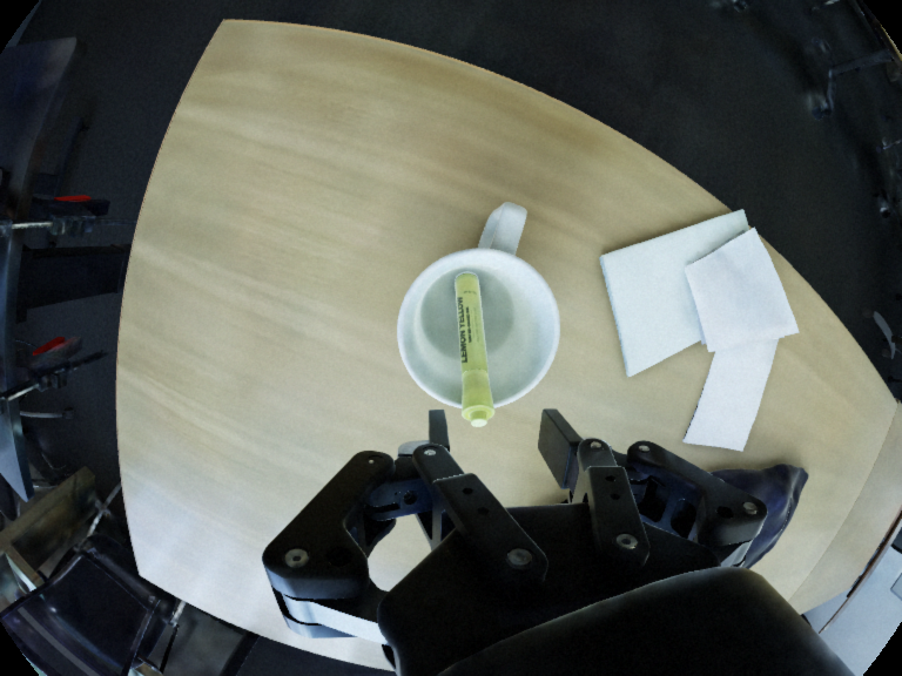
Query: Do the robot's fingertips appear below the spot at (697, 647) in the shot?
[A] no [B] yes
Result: A
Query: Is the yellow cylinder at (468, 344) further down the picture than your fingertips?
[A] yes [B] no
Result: B
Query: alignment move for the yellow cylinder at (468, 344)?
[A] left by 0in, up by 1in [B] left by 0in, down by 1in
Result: A
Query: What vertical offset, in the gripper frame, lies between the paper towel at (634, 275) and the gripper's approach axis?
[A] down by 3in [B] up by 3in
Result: B
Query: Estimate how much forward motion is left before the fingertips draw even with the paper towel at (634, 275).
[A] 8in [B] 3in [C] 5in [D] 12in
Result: C
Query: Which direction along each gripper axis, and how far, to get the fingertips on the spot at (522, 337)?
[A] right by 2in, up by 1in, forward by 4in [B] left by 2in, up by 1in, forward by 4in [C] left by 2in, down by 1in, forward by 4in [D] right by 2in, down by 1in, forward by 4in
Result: A
